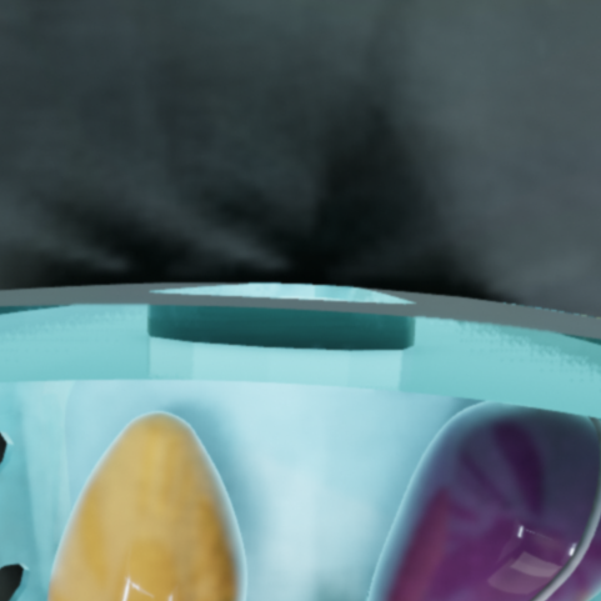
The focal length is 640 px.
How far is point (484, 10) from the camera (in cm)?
9.2
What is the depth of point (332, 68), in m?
0.100
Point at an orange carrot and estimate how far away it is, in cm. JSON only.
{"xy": [188, 575], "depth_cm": 9.8}
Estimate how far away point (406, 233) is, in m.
0.107
